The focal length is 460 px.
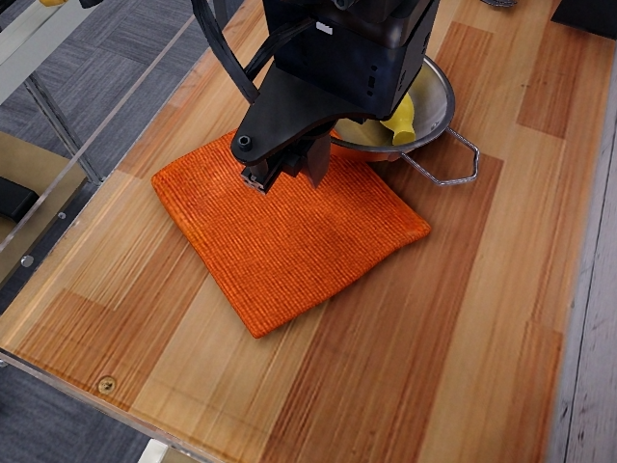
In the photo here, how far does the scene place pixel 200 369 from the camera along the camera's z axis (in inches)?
8.18

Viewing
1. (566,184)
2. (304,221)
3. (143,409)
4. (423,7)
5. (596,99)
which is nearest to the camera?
(423,7)

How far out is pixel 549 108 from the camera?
0.939 ft

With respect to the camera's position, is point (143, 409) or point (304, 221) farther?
point (304, 221)

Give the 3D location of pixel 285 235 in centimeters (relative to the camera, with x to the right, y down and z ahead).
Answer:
(-1.2, 0.2, 23.5)

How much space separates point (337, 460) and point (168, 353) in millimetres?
89

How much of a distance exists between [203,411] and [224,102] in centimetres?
17.8

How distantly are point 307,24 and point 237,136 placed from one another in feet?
0.15

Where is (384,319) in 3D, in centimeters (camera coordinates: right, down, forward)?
(3.7, 4.3, 22.1)

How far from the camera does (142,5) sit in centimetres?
121.6

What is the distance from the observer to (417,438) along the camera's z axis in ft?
0.65

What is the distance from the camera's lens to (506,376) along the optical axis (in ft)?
0.69

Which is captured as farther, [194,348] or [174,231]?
[174,231]

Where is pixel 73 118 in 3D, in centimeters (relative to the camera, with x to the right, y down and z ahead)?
(-53.2, -25.7, 103.5)

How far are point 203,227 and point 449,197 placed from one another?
0.442ft

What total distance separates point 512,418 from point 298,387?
9.6 centimetres

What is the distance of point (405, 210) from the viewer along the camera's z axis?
241 millimetres

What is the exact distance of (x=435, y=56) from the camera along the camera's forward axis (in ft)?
1.00

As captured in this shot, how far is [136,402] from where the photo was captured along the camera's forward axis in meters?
0.20

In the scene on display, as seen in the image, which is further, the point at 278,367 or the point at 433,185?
the point at 433,185

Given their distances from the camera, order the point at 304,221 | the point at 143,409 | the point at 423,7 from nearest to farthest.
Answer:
the point at 423,7 → the point at 143,409 → the point at 304,221

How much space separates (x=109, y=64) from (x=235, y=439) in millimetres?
1140

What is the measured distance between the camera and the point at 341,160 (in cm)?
25.5
